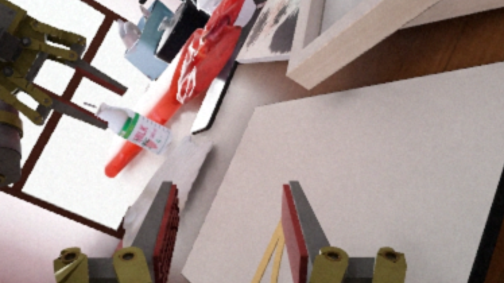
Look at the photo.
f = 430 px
<question>Measure how far pixel (437, 7) sits above or below the gripper's centerline in the wrist view. Reply in plain English.</question>
<answer>Around 8.5 centimeters up, I think.</answer>
<question>Is moving up or moving down in the wrist cam view what aims the gripper at pixel (223, 244)? Reply in plain English.</question>
<answer>Down from the camera's view.</answer>
<question>Tell me how to nudge the arm so it's aiming right at pixel (216, 255). Reply in plain English.</question>
<answer>Slide 1.3 centimeters left and 13.8 centimeters down.</answer>
